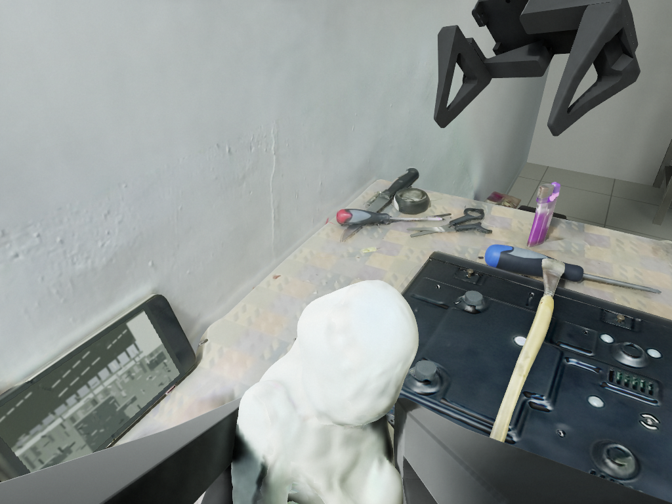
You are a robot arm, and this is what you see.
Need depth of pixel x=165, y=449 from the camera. 65 mm, roughly.
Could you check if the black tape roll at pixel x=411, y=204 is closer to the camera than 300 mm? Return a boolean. false
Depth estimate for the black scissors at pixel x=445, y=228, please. Looks like 567 mm.
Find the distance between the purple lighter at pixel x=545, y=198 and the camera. About 503 mm from the camera.
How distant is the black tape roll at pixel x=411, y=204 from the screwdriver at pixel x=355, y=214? Roughly 79 mm in a straight line.
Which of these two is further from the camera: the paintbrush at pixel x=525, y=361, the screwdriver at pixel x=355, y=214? Probably the screwdriver.
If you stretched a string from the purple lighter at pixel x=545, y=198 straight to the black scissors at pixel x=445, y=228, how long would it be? They're about 115 mm apart.
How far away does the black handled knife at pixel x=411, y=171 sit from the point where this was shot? 679 mm or so.
